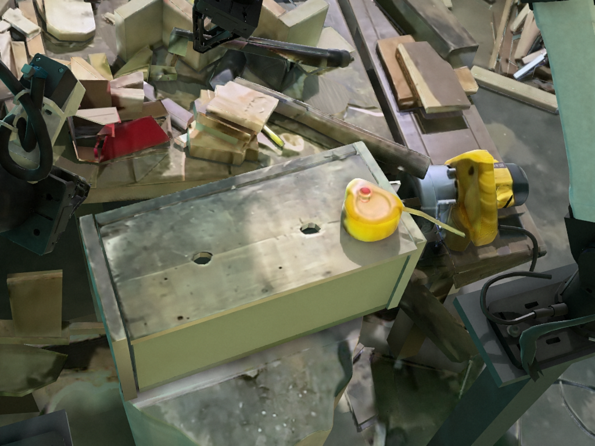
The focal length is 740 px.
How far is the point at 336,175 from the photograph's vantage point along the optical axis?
81.1 centimetres

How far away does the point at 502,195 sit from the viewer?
4.255ft

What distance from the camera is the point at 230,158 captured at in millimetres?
964

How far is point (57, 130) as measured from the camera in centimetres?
58.6

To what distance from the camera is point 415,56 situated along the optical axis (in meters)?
1.55

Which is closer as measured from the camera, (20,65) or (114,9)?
(20,65)

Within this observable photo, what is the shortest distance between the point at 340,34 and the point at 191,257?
58.1 centimetres

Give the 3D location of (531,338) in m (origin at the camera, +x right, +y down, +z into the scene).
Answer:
(0.206, 0.102, 0.657)

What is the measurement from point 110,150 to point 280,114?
0.25 m

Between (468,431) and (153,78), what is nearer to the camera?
(468,431)

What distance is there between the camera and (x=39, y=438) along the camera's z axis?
1.948ft

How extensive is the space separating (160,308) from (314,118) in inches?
16.65

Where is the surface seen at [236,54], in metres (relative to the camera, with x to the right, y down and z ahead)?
(-0.087, -0.240, 1.062)

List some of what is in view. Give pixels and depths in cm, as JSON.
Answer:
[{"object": "brown board", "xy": [437, 91], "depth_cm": 149.3}, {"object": "wooden block", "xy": [217, 145], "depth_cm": 95.7}, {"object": "weathered wooden box", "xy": [156, 302], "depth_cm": 69.5}, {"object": "red cardboard box", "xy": [144, 130], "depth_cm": 92.7}]

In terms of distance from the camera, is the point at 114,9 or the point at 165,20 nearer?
the point at 165,20

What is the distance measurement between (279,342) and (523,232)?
63.4 centimetres

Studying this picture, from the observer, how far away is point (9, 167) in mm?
557

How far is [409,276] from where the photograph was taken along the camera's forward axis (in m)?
0.83
